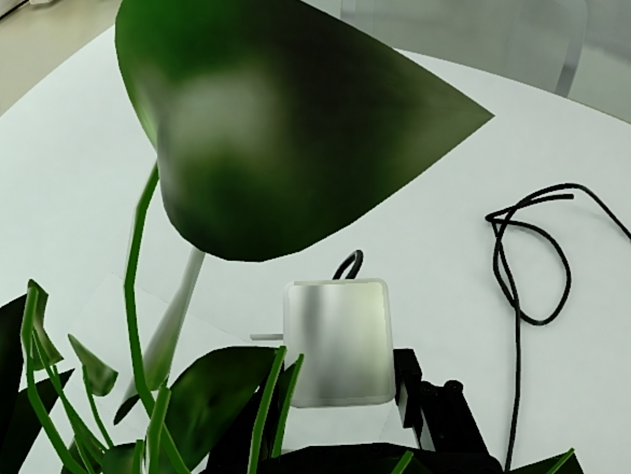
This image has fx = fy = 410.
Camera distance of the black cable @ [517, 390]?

11.1 inches.

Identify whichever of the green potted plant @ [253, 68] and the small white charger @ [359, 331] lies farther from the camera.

The small white charger.

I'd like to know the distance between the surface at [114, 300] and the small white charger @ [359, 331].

11.2 inches.

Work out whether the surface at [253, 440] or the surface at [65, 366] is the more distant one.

The surface at [65, 366].

